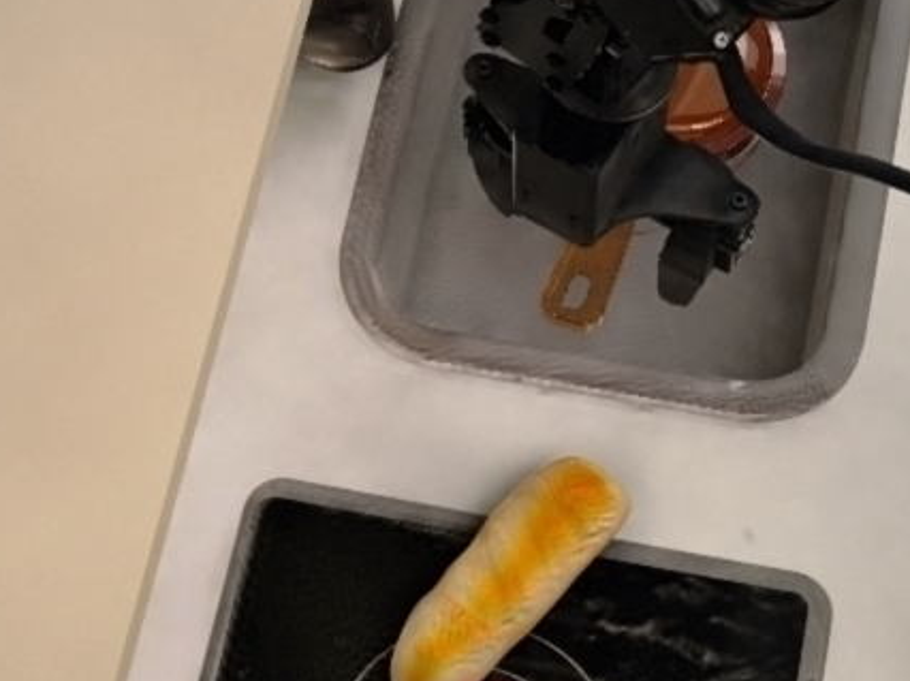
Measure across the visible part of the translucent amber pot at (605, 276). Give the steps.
Real size ≈ 2.1 cm
Edges: (559, 259), (615, 279)
Size in pixels = √((615 − 559)² + (279 − 259)²) = 59 px
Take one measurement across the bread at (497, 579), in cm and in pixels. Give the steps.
Real size ≈ 3.3 cm
Edges: (463, 550), (541, 618)
Size in pixels = √((541 − 463)² + (618 − 550)²) = 103 px
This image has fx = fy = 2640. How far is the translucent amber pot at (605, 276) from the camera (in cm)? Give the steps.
Distance from the camera = focal length × real size ÷ size in pixels = 2640 × 2.1 ÷ 59 = 94.0 cm
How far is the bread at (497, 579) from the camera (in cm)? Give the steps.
Distance from the camera = focal length × real size ÷ size in pixels = 2640 × 3.3 ÷ 103 = 84.6 cm
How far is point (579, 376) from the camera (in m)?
0.886
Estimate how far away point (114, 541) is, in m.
0.414
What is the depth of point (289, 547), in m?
0.866
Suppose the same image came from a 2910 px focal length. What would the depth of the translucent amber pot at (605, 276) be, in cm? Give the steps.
Distance from the camera = focal length × real size ÷ size in pixels = 2910 × 2.1 ÷ 59 = 103.6 cm
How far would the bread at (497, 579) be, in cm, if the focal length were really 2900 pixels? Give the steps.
Distance from the camera = focal length × real size ÷ size in pixels = 2900 × 3.3 ÷ 103 = 92.9 cm
